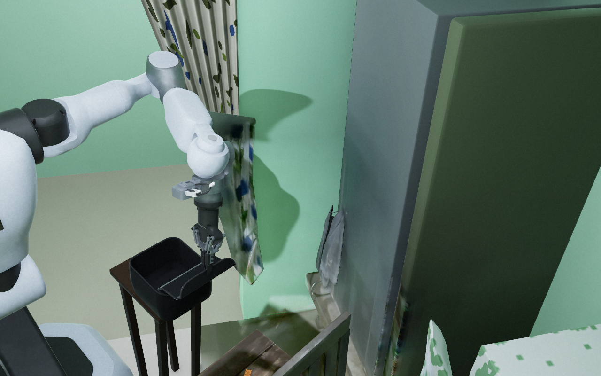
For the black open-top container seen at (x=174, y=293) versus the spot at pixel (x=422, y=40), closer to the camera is the spot at pixel (x=422, y=40).
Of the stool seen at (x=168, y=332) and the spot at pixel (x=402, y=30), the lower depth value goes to the spot at pixel (x=402, y=30).
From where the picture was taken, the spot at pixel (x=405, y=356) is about 1.68m away.
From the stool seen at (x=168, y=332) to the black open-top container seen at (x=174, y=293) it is 0.69m.
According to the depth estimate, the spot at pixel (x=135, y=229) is 2.76m from the camera.
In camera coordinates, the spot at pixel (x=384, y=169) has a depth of 1.48m.
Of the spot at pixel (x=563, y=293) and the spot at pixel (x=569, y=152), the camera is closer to the spot at pixel (x=569, y=152).
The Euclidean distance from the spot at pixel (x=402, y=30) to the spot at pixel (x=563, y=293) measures 1.15m.
